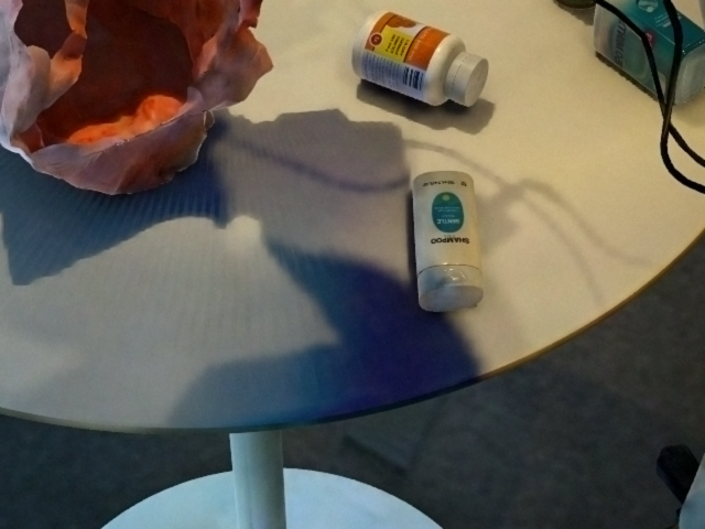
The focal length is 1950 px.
Input: I want to know how far the white shampoo bottle seen at (x=443, y=218) is from the camera.
Output: 1.38 metres
Input: In three-dimensional space, how far apart are the point at (x=154, y=462) and the white shampoo bottle seen at (x=443, y=218)?
Output: 1.28 metres
Input: Determine whether the point at (x=453, y=10) is positioned at a distance of less than 1.1 metres from the camera.
Output: no
Input: closest to cam between the point at (x=248, y=195) and the point at (x=79, y=518)?
Output: the point at (x=248, y=195)
Input: When you look at this picture and think about how far things are from the camera, which would you say is nearer, the point at (x=154, y=462) or the point at (x=68, y=27)?
Output: the point at (x=68, y=27)
Input: Judging by depth only, is the point at (x=695, y=451) nearer to the viewer than the point at (x=213, y=334)?
Output: no
